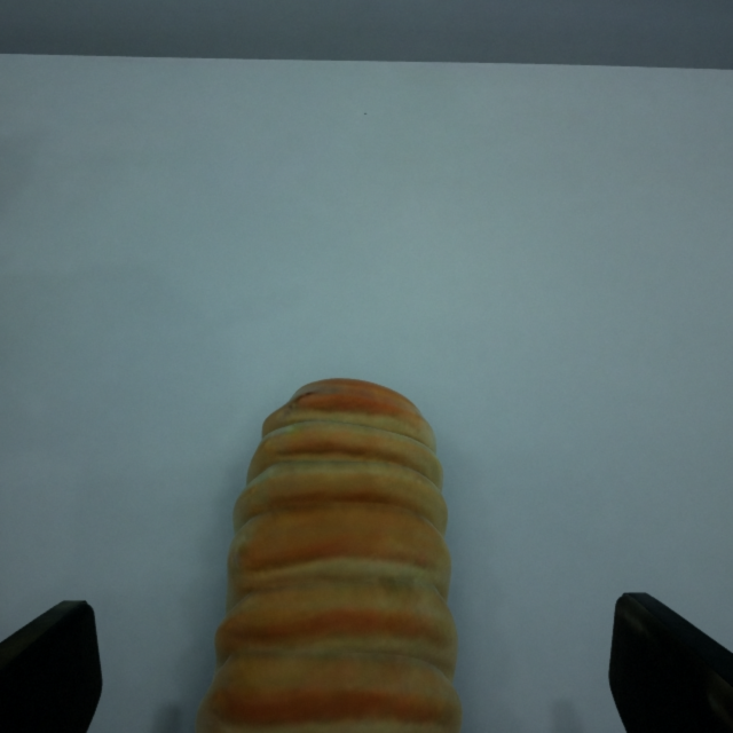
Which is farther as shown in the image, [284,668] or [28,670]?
[284,668]

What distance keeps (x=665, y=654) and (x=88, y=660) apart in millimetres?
102

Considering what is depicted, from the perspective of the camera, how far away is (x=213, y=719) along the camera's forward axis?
139 millimetres

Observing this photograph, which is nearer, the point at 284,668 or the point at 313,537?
the point at 284,668

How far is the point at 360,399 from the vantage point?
0.641 ft

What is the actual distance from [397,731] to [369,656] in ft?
0.05

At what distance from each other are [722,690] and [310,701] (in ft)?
0.27

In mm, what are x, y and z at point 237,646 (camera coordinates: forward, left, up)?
(149, 32, -69)

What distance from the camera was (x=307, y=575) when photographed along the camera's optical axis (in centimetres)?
15.4

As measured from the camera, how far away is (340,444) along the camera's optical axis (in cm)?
18.1

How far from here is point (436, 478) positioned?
0.631 feet

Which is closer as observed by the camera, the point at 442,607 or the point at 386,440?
the point at 442,607

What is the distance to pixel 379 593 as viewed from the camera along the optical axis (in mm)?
150

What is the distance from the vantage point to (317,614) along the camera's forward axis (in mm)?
144

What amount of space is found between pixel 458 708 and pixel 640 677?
54mm

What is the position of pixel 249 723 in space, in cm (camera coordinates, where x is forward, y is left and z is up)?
(13.2, 2.6, -7.8)

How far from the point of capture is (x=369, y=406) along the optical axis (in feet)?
0.64
